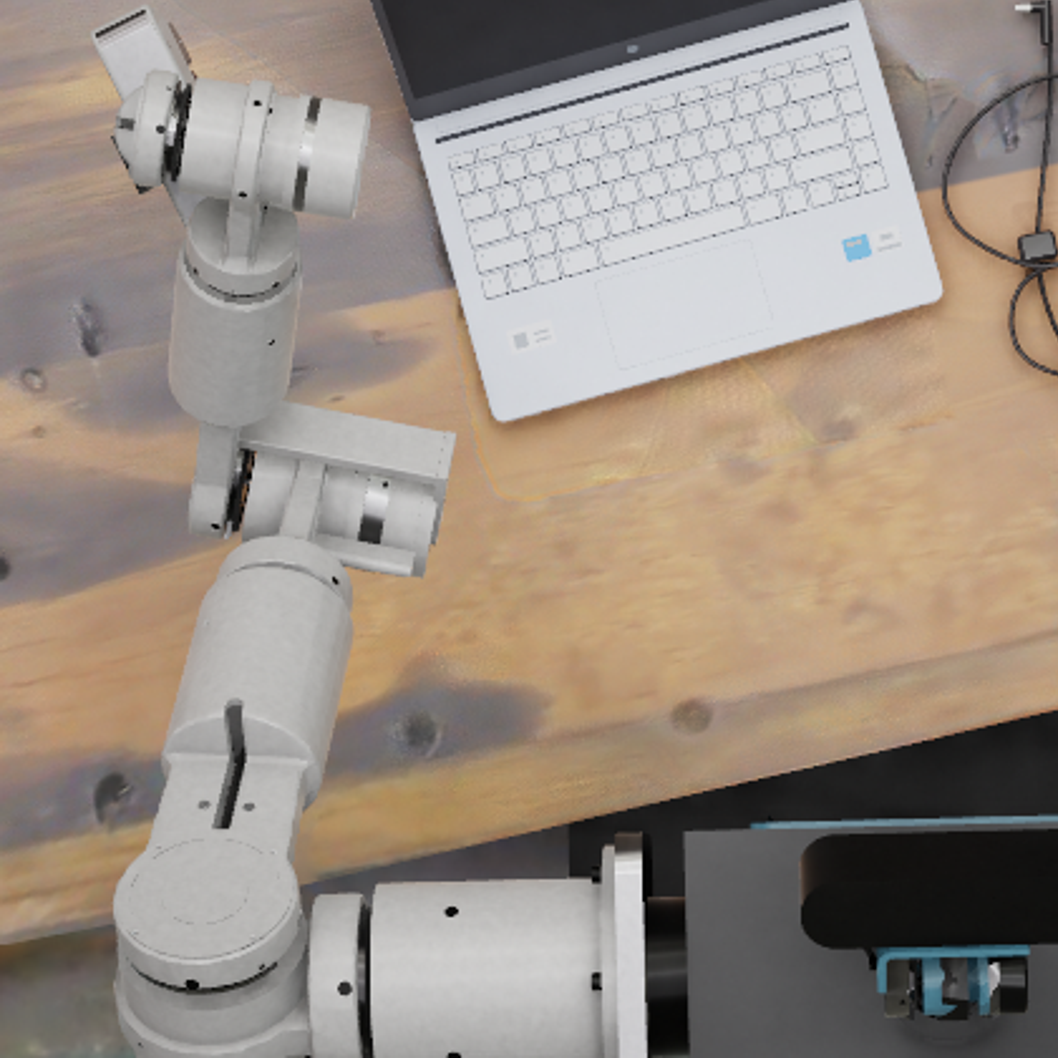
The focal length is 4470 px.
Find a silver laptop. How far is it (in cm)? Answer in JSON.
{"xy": [625, 238], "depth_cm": 306.0}
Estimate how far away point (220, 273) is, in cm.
255.8
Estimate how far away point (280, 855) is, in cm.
251.0
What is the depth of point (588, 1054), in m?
2.489
